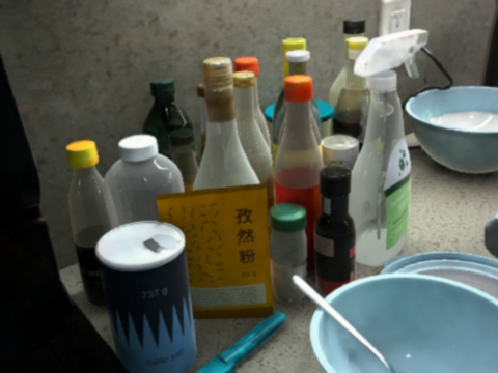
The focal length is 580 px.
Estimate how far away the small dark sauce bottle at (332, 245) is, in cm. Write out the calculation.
Real span ≈ 4.5 cm
Edges: (314, 245), (355, 245)
Span in the image = 355 - 314 = 41 px
Depth = focal length × real span / span in the image = 580 × 4.5 / 41 = 63.7 cm
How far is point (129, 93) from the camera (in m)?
0.76
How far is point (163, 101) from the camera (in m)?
0.73
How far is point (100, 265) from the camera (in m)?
0.55
